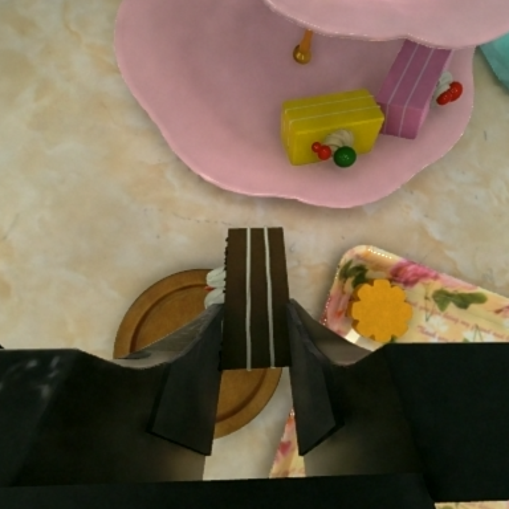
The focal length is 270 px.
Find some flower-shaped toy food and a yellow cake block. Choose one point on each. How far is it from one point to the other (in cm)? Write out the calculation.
Flower-shaped toy food: pixel (386, 314), depth ≈ 19.2 cm
Yellow cake block: pixel (332, 131), depth ≈ 17.5 cm
Offset across the image ≈ 12.9 cm
Depth offset = 19.2 − 17.5 = 1.7 cm
Straight-line distance = √(offset across the image² + depth offset²) = √(12.9² + 1.7²) = 13.0 cm
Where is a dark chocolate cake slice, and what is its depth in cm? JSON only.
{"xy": [261, 333], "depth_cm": 12.3}
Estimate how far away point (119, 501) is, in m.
0.02
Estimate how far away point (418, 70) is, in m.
0.18
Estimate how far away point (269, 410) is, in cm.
19.0
